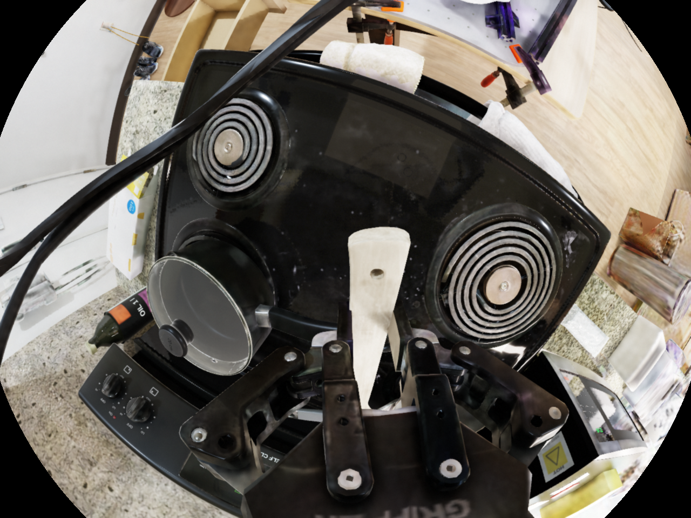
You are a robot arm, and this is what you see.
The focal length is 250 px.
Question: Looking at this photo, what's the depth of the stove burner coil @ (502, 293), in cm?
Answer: 31.6 centimetres

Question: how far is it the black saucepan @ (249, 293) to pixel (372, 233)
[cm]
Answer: 25.8 centimetres

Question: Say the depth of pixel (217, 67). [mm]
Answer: 280 millimetres

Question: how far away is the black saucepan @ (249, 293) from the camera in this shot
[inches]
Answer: 12.4 inches

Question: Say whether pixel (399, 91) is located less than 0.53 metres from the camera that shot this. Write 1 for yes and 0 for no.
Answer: 1

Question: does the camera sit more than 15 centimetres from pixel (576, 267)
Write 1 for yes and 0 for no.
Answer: 1

